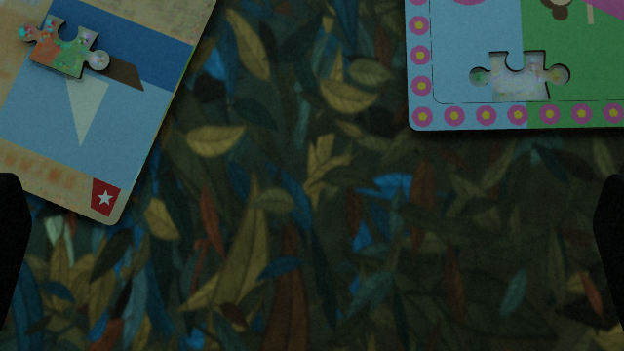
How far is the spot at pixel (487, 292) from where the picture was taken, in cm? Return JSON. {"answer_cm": 33.2}
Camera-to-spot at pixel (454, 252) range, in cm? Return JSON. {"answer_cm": 33.5}
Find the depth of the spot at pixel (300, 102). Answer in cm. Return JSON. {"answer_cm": 34.6}
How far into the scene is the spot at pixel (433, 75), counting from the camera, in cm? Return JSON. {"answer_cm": 34.1}
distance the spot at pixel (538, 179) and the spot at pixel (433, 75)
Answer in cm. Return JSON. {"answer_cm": 7.8}
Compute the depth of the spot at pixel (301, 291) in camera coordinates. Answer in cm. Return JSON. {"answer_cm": 33.4}
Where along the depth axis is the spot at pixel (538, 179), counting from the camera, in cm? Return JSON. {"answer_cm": 33.9}
